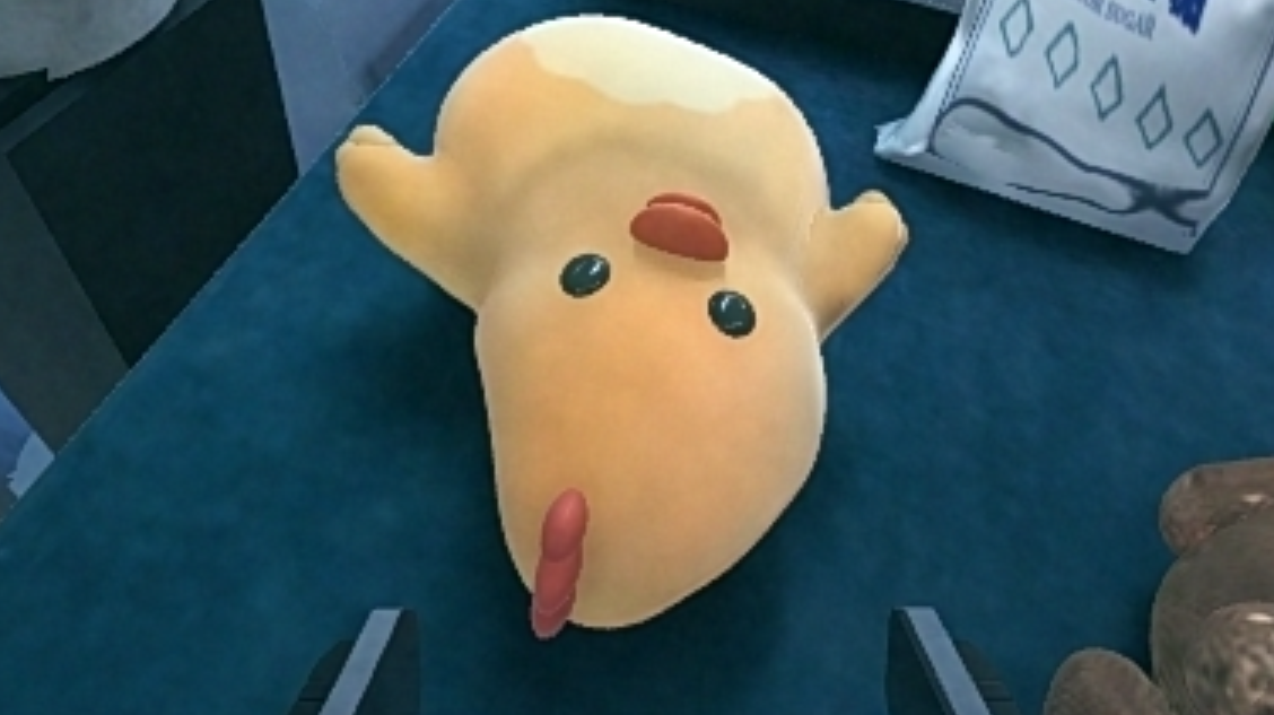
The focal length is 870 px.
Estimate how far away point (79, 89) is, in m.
0.337
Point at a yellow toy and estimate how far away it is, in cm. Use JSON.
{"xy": [659, 418], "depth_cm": 19.6}
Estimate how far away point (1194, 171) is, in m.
0.343
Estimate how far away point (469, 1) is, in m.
0.408
